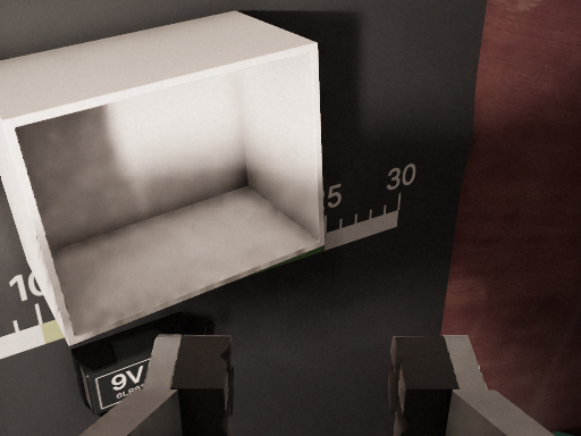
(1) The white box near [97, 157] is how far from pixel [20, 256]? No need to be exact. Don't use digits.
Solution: Five centimetres
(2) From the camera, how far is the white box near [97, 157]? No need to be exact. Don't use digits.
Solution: Twenty-eight centimetres
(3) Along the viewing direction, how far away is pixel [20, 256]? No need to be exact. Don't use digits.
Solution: Twenty-eight centimetres
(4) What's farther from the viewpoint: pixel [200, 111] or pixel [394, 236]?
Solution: Pixel [394, 236]
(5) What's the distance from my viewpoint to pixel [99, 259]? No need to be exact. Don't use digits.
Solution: Twenty-eight centimetres
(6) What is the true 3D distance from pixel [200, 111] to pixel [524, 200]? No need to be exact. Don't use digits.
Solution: Twenty-five centimetres
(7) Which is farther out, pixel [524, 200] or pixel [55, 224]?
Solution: Pixel [524, 200]
